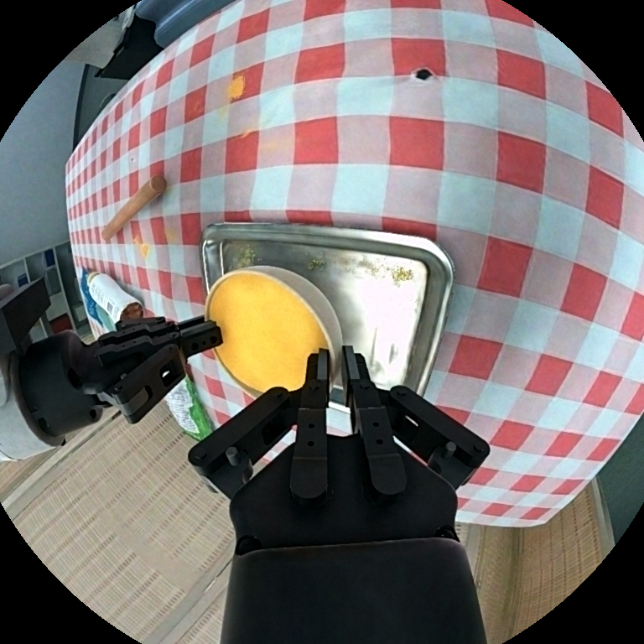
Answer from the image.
Aiming the tool tip at the brown wooden rolling pin seen at [149, 193] without moving forward requires 22.4 centimeters left and 13.4 centimeters up.
The side-to-side move that centers the gripper on the white bottle seen at [109, 298] is 39.9 centimeters left.
The approach-axis offset between the TCP and the brown wooden rolling pin seen at [149, 193] is 15.0 centimeters.
